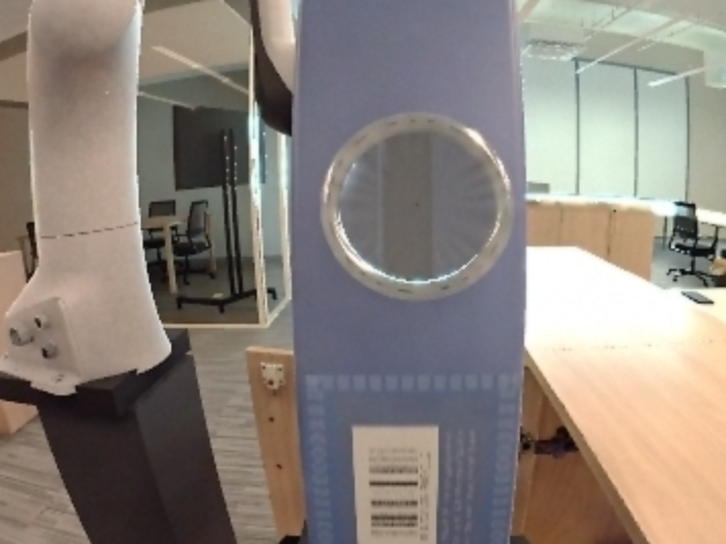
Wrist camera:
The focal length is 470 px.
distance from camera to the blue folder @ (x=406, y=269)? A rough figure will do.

0.07m

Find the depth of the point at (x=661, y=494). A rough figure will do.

0.28m

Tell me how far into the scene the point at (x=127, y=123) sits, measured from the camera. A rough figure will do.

0.39m

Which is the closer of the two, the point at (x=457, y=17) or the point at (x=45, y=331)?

the point at (x=457, y=17)

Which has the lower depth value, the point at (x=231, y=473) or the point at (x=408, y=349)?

the point at (x=408, y=349)

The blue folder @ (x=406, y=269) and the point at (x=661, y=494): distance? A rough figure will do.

0.36m

